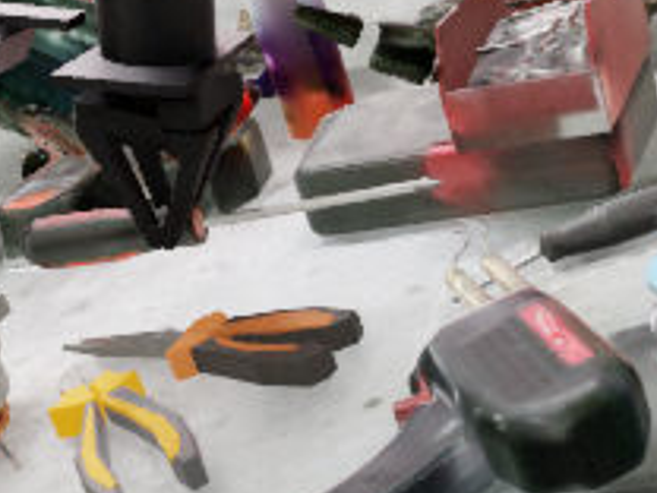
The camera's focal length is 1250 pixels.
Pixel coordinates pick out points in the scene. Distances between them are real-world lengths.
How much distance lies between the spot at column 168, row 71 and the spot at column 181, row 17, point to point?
~2.6 cm.
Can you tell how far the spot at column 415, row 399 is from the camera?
~52.4 cm.
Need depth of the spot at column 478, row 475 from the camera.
~47.9 cm.
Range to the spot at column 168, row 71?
~61.4 cm.
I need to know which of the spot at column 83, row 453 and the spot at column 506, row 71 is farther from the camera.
The spot at column 506, row 71.
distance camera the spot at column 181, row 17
~61.3 cm.
